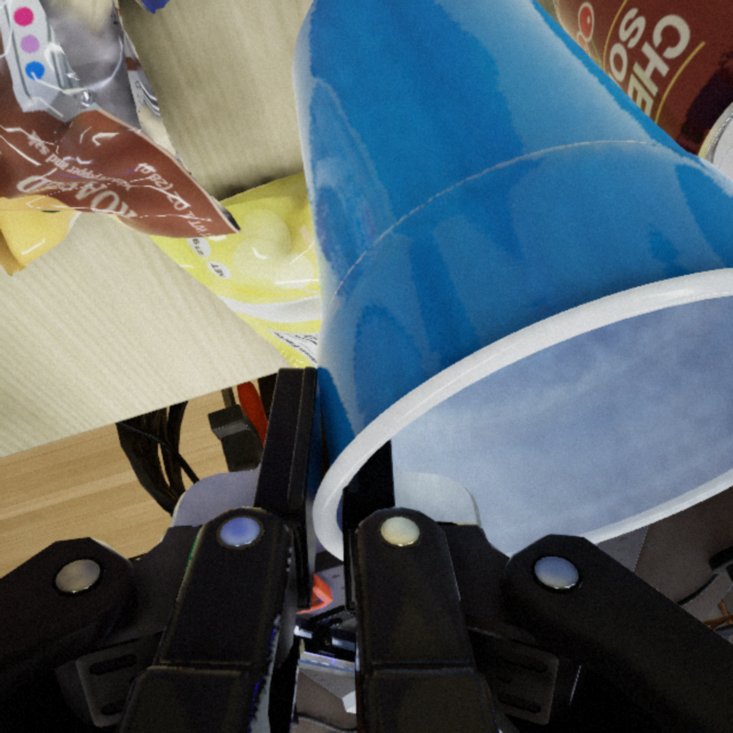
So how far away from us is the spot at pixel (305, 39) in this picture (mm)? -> The depth is 158 mm.
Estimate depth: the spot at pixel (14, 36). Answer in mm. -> I'd estimate 164 mm.
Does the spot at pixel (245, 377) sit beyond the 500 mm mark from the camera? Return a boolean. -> False
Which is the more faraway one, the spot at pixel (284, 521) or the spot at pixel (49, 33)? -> The spot at pixel (49, 33) sits farther back.
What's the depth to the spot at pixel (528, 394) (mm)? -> Somewhere near 166 mm.
